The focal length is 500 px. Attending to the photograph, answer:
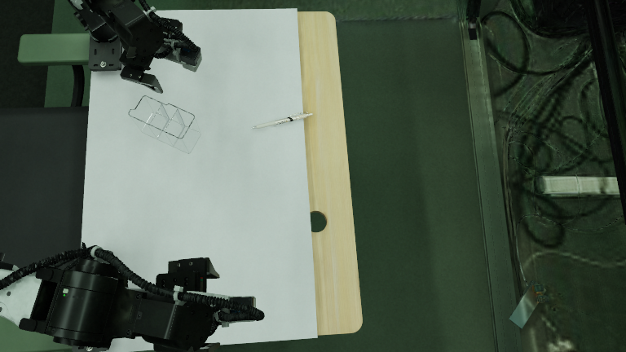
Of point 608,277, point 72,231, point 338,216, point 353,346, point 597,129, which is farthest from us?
point 597,129

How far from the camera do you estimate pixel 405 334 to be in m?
1.683

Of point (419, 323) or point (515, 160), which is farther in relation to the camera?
point (515, 160)

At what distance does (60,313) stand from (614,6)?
2.137 m

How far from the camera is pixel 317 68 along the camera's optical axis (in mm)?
1246

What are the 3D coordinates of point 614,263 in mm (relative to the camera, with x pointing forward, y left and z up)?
(1809, -1087, -316)

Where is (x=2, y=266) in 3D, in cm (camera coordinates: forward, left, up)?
(68.1, 42.3, -12.4)

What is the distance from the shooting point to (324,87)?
123.2 cm

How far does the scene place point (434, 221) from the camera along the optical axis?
1.807 metres

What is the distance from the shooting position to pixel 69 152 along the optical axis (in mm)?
1332

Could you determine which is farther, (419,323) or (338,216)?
(419,323)

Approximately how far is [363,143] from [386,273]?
48.3 cm

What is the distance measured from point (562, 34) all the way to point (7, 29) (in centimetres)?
220.9

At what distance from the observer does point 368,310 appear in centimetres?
169.8

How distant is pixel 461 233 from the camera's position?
1.801m

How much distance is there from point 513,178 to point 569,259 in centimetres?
34.6

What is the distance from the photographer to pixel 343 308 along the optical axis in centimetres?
108.5

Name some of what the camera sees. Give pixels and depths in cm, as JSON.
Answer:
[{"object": "clear plastic pen holder", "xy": [182, 124], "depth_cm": 113.8}]
